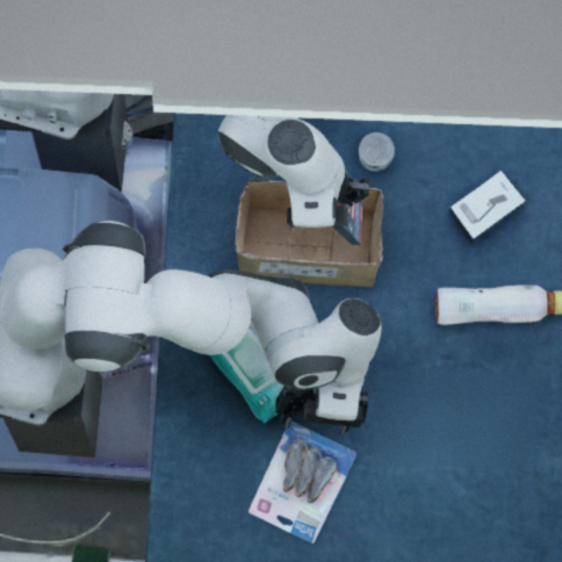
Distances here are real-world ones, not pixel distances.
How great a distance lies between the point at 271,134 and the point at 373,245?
59.8 centimetres

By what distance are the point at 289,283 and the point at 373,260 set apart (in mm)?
380

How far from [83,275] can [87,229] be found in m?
0.073

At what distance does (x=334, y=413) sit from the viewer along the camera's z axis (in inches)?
166.71

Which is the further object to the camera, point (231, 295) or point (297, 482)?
point (297, 482)

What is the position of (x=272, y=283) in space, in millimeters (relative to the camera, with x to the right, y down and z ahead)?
(-13, 4, 4177)

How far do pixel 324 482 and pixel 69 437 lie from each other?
1.715 ft

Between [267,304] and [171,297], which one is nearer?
[171,297]

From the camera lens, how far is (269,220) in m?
4.608

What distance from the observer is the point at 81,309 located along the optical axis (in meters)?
3.878

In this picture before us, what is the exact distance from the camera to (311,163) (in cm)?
399.8

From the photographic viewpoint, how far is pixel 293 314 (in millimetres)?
4170

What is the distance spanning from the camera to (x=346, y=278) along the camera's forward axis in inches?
178.54

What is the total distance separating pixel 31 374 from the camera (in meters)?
4.155

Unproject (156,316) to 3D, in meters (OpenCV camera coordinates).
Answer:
(-0.180, 0.051, 3.893)

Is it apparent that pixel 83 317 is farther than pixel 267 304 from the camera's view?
No

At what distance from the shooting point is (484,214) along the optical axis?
459.0 centimetres
